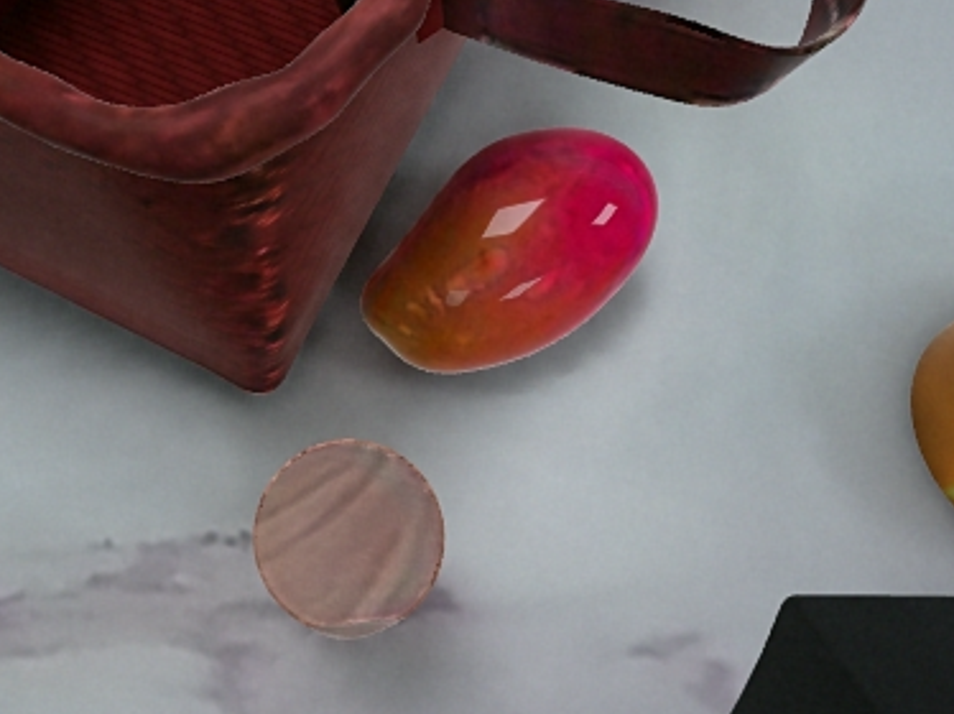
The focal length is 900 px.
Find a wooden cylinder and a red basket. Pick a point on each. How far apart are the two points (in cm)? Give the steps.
Wooden cylinder: at (312, 546), depth ≈ 20.0 cm
Red basket: at (136, 75), depth ≈ 36.0 cm
Offset in the image plane ≈ 16.6 cm
Depth offset = 36.0 - 20.0 = 16.0 cm
Total distance = √(offset in the image plane² + depth offset²) = √(16.6² + 16.0²) = 23.1 cm
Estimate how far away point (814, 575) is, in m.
0.296
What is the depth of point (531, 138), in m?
0.293
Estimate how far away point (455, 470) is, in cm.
30.8
